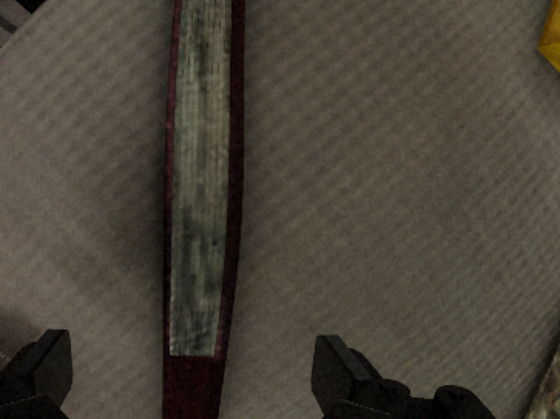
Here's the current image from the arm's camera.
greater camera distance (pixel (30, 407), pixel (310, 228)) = pixel (310, 228)
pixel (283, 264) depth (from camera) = 214 mm
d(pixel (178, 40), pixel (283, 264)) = 116 mm
